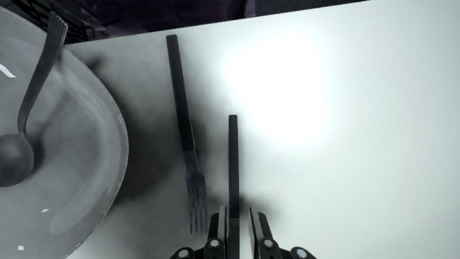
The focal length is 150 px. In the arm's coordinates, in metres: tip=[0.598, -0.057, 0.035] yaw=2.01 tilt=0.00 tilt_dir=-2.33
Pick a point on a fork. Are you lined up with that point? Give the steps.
Fork: pixel (178, 87)
Where the gripper would land: (236, 201)
Error right in the image ≈ -0.056 m
Error up in the image ≈ 0.118 m
Image right, in the arm's axes = (cos(yaw), sin(yaw)) = (cos(2.01), sin(2.01)) = (-0.425, 0.905)
Image up, in the arm's axes = (-sin(yaw), cos(yaw)) = (-0.905, -0.425)
Move = error right × image right + error up × image up = -0.056 × (-0.425, 0.905) + 0.118 × (-0.905, -0.425) = (-0.083, -0.101) m
New position = tip + move = (0.598, -0.057) + (-0.083, -0.101) = (0.515, -0.158) m
Length of the move = √((-0.083)² + (-0.101)²) = 0.131 m
Lined up (within 0.02 m)? 0.131 ≥ 0.02, so no
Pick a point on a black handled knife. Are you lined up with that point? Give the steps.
Black handled knife: pixel (233, 156)
Where the gripper would land: (236, 201)
Error right in the image ≈ -0.003 m
Error up in the image ≈ 0.049 m
Image right, in the arm's axes = (cos(yaw), sin(yaw)) = (cos(2.01), sin(2.01)) = (-0.425, 0.905)
Image up, in the arm's axes = (-sin(yaw), cos(yaw)) = (-0.905, -0.425)
Move = error right × image right + error up × image up = -0.003 × (-0.425, 0.905) + 0.049 × (-0.905, -0.425) = (-0.043, -0.024) m
New position = tip + move = (0.598, -0.057) + (-0.043, -0.024) = (0.555, -0.081) m
Length of the move = √((-0.043)² + (-0.024)²) = 0.049 m
Lined up (within 0.02 m)? 0.049 ≥ 0.02, so no
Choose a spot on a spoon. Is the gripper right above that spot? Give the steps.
Spoon: pixel (11, 163)
Where the gripper would land: (236, 201)
Error right in the image ≈ -0.232 m
Error up in the image ≈ 0.042 m
Image right, in the arm's axes = (cos(yaw), sin(yaw)) = (cos(2.01), sin(2.01)) = (-0.425, 0.905)
Image up, in the arm's axes = (-sin(yaw), cos(yaw)) = (-0.905, -0.425)
Move = error right × image right + error up × image up = -0.232 × (-0.425, 0.905) + 0.042 × (-0.905, -0.425) = (0.061, -0.228) m
New position = tip + move = (0.598, -0.057) + (0.061, -0.228) = (0.659, -0.285) m
Length of the move = √(0.061² + (-0.228)²) = 0.236 m
Lined up (within 0.02 m)? 0.236 ≥ 0.02, so no
